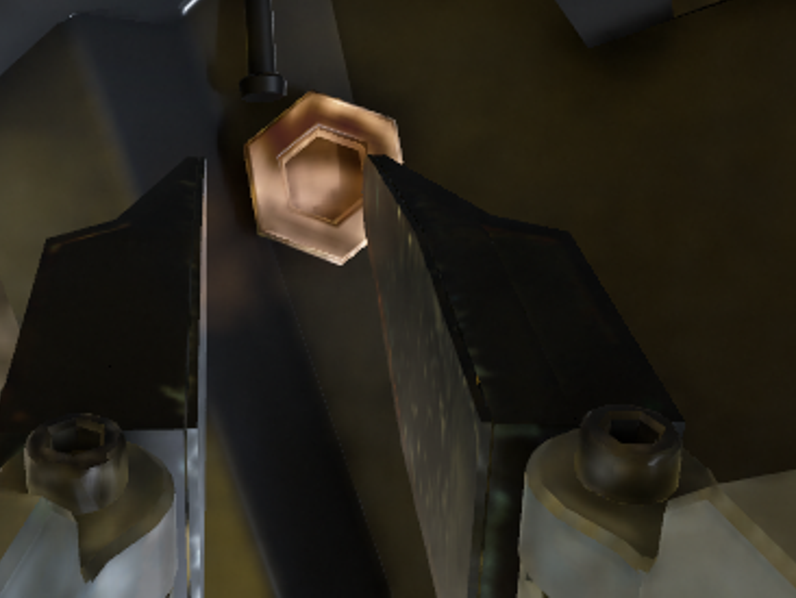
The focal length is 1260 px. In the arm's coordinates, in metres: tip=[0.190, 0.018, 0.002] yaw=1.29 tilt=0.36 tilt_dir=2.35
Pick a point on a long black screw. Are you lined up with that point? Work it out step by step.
Long black screw: pixel (255, 3)
Spot straight below the gripper: (191, 146)
Gap right in the picture ≈ 0.011 m
Gap up in the picture ≈ 0.022 m
Picture right, in the arm's axes = (cos(yaw), sin(yaw)) = (cos(1.29), sin(1.29)) = (0.277, 0.961)
Picture up, in the arm's axes = (-sin(yaw), cos(yaw)) = (-0.961, 0.277)
Move = gap right × picture right + gap up × picture up = 0.011 × (0.277, 0.961) + 0.022 × (-0.961, 0.277) = (-0.018, 0.017) m
New position = tip + move = (0.190, 0.018) + (-0.018, 0.017) = (0.172, 0.035) m
Length of the move = √((-0.018)² + 0.017²) = 0.025 m
Lined up (within 0.02 m)? 0.025 ≥ 0.02, so no
